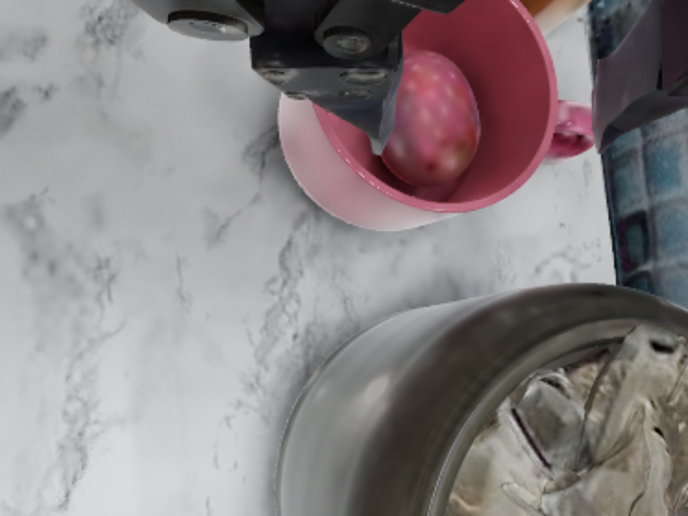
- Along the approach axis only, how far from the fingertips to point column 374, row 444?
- 2.1 cm
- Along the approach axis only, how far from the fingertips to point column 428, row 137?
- 11.7 cm
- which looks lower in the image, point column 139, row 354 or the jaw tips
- point column 139, row 354
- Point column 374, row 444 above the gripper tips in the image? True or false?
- false
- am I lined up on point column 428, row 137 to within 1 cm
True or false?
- false
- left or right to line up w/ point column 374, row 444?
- left
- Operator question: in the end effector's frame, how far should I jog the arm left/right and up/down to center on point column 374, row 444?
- 2.9 cm left, 8.8 cm down
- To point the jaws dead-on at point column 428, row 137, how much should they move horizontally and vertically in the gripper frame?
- 0.4 cm left, 3.0 cm up
